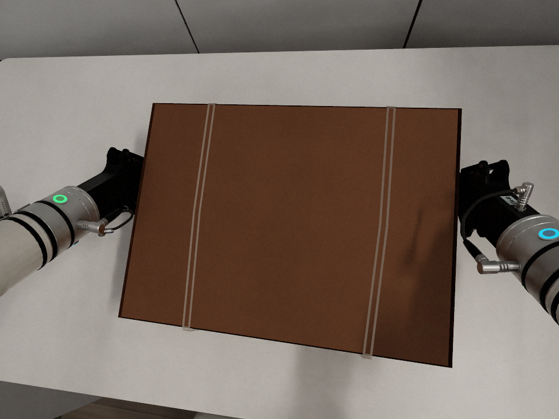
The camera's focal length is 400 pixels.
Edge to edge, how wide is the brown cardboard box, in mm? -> Somewhere near 376 millimeters.
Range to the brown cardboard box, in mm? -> About 446 millimeters from the camera.
